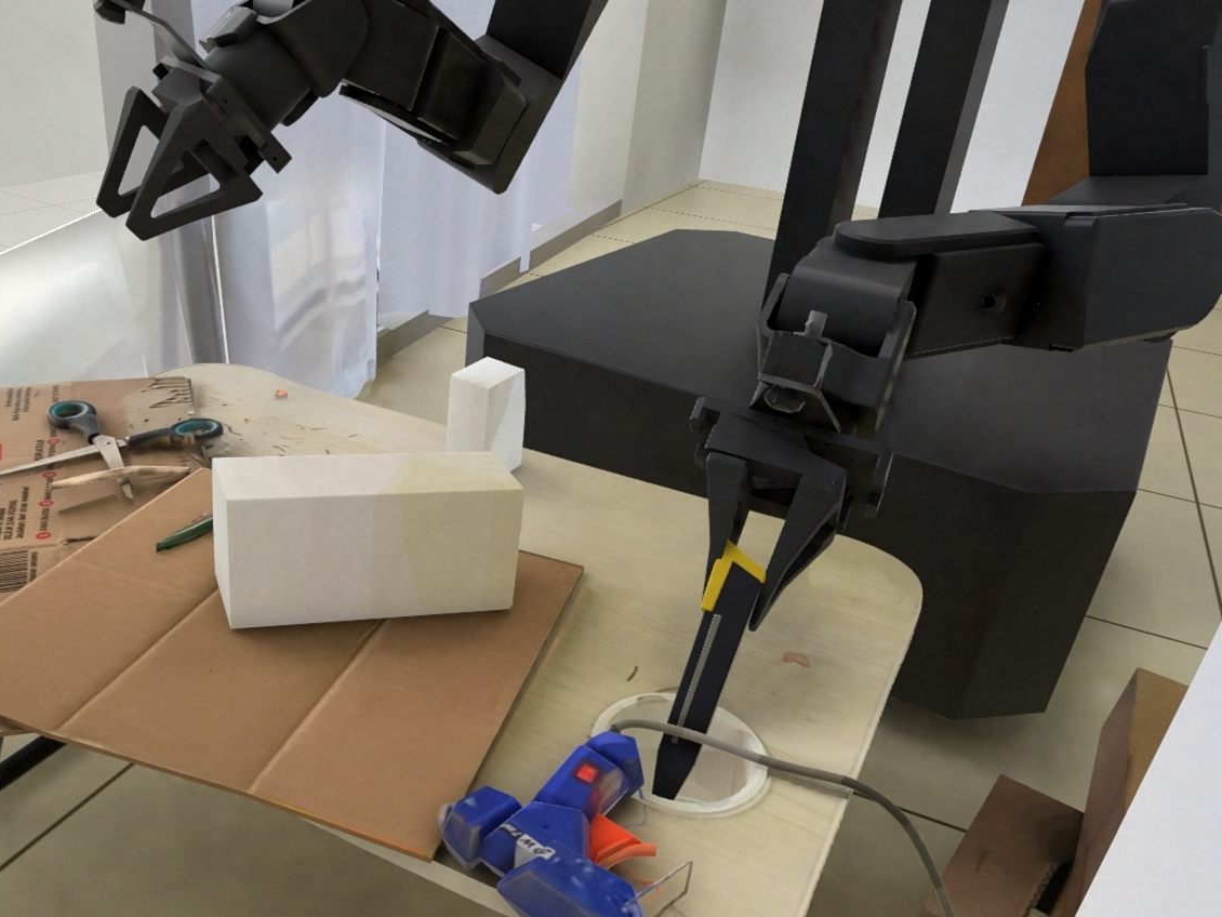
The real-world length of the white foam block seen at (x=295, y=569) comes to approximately 15.6 cm.
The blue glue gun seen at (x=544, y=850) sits 39.2 cm from the camera.
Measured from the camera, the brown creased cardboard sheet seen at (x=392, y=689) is 49.9 cm away.
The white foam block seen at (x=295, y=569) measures 8.7 cm across.
